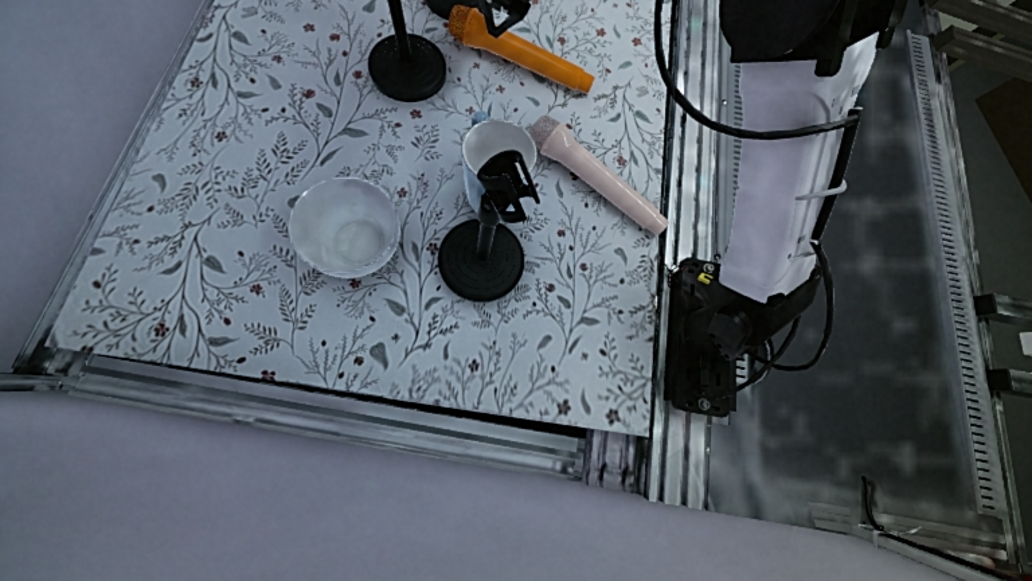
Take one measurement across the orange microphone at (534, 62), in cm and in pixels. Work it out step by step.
True span ≈ 23.1 cm
Opposite edges: (450, 15), (588, 93)
Apparent span = √((588 − 450)² + (93 − 15)²) = 159 px
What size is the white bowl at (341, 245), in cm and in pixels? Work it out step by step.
True span ≈ 12.2 cm
Opposite edges: (307, 189), (382, 265)
Apparent span = √((382 − 307)² + (265 − 189)²) = 107 px
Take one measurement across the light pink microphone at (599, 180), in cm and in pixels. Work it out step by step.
True span ≈ 23.2 cm
Opposite edges: (535, 122), (658, 234)
Apparent span = √((658 − 535)² + (234 − 122)²) = 166 px
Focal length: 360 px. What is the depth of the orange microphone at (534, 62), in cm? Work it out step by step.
Depth = focal length × true span / apparent span = 360 × 23.1 / 159 = 52.3 cm
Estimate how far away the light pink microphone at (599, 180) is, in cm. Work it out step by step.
Depth = focal length × true span / apparent span = 360 × 23.2 / 166 = 50.3 cm
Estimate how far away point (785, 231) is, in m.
0.287
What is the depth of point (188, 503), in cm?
21.4
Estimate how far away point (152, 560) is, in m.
0.157
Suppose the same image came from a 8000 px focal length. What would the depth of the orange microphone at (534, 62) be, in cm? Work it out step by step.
Depth = focal length × true span / apparent span = 8000 × 23.1 / 159 = 1162.3 cm
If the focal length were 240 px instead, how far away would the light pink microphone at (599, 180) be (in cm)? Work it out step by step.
Depth = focal length × true span / apparent span = 240 × 23.2 / 166 = 33.5 cm
